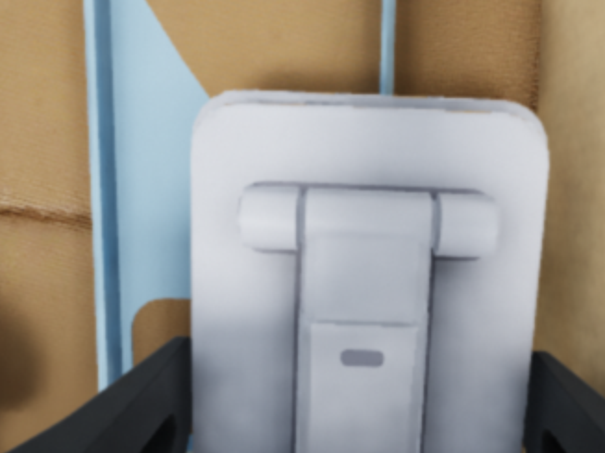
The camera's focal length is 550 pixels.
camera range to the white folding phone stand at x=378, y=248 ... 92mm
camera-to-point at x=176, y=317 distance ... 149mm
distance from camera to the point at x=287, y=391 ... 102mm
